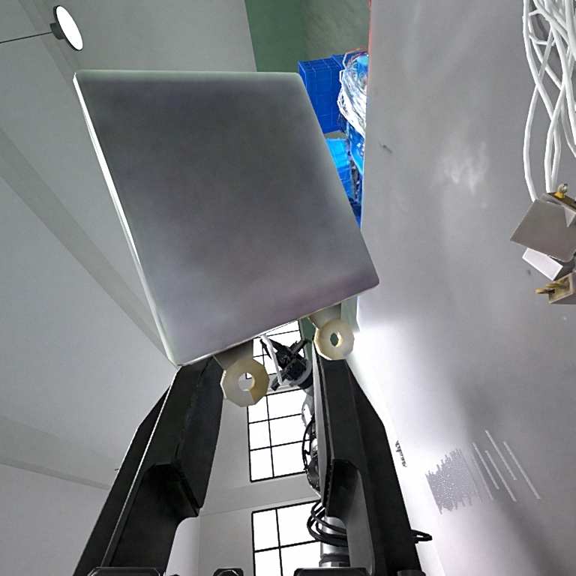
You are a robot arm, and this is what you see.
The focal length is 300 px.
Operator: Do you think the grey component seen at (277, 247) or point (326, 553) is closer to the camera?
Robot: the grey component seen at (277, 247)
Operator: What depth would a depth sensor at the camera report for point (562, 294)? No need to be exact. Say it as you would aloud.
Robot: fifteen centimetres
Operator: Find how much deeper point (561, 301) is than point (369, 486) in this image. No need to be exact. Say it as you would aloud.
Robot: nine centimetres
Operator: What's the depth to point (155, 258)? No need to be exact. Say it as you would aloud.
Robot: three centimetres
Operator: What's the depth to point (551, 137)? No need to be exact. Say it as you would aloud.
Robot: twenty centimetres
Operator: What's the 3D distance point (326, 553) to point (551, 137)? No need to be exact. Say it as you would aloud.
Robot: fifty-five centimetres
